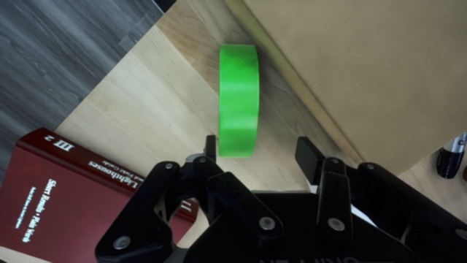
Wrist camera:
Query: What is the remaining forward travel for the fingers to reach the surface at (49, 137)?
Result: The axial distance from the jaws to the surface at (49, 137) is 10 cm.
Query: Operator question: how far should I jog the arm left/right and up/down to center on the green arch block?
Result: Centering the claw on the green arch block means moving it 1 cm to the left and 3 cm up.
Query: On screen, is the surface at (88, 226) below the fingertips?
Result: Yes.
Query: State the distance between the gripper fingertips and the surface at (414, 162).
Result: From the fingertips, the distance to the surface at (414, 162) comes to 19 cm.
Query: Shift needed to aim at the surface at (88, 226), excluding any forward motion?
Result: The planar move that aligns the end effector with the surface at (88, 226) is 22 cm to the left and 17 cm down.
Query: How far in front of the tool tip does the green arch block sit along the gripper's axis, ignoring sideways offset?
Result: The gripper's remaining advance to be level with the green arch block is 4 cm.
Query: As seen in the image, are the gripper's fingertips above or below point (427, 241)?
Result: In the image, the gripper's fingertips are above point (427, 241).
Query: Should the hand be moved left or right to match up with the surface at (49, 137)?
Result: From the hand's current position, the surface at (49, 137) is to the left.
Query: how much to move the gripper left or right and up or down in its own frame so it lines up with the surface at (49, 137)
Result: Aligning the claw with the surface at (49, 137) in gripper coordinates takes 25 cm to the left and 3 cm down.
